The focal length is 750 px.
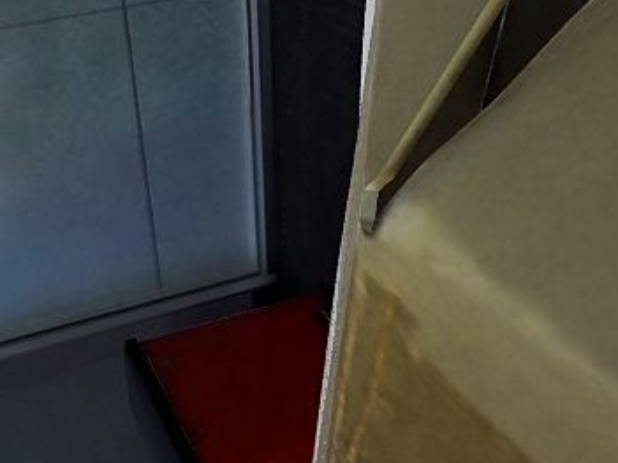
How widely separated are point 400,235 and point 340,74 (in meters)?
1.908

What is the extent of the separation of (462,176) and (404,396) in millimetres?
26

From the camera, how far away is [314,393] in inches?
79.48

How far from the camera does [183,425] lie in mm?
1885

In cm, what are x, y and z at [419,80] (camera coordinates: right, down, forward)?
(1.2, -1.6, 8.3)

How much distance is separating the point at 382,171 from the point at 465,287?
1.9cm

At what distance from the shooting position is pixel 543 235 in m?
0.063

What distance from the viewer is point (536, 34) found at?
0.204 meters

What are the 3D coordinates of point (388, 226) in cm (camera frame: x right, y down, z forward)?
(0.7, 0.0, 7.4)

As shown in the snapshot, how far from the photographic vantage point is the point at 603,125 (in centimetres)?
6.2

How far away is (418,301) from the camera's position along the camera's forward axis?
73 millimetres

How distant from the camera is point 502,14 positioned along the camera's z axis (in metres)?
0.215

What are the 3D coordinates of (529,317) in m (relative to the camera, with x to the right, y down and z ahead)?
(0.018, 0.007, 0.063)

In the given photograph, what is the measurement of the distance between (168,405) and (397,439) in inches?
75.96

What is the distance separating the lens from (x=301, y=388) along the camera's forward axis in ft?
6.667

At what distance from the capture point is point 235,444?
1.844 m
